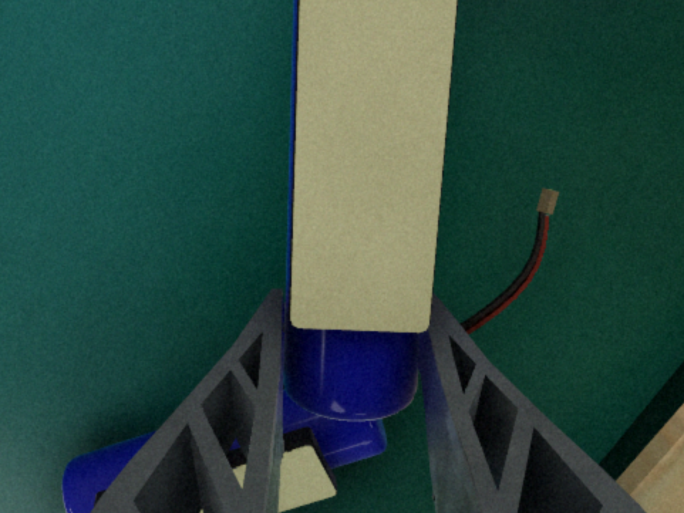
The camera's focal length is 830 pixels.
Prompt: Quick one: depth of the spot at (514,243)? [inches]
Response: 6.4 inches

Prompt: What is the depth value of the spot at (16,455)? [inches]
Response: 6.9 inches

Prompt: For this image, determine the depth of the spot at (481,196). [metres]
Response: 0.160 metres

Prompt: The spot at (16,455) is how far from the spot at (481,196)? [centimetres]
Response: 11.2 centimetres

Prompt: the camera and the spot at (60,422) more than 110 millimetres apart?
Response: yes

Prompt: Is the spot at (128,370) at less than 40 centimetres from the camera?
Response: yes

